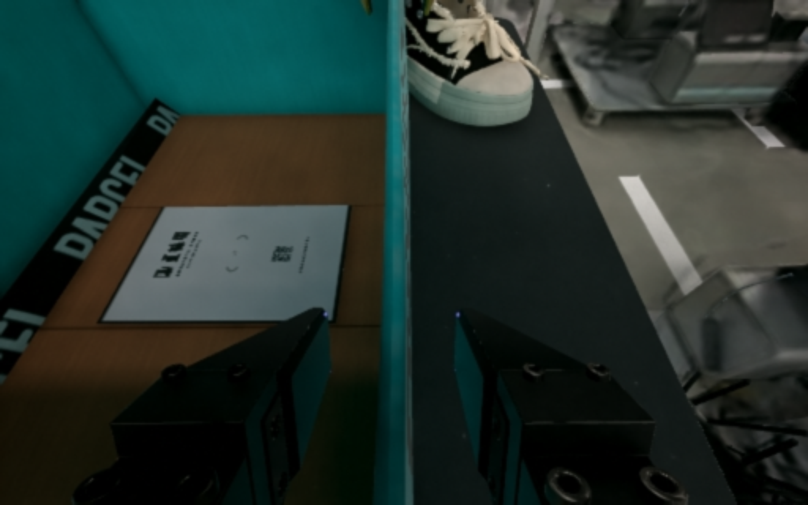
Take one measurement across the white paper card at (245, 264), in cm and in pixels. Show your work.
True size ≈ 16.8 cm
Edge pixels: (129, 264), (343, 264)
Size in pixels = 343 - 129 = 214 px
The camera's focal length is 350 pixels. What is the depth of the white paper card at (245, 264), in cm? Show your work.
Distance from the camera = focal length · true size / size in pixels = 350 · 16.8 / 214 = 27.5 cm
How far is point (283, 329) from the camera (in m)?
0.081
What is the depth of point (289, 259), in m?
0.276
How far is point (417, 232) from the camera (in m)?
0.298
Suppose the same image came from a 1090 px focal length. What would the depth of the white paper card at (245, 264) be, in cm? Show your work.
Distance from the camera = focal length · true size / size in pixels = 1090 · 16.8 / 214 = 85.6 cm
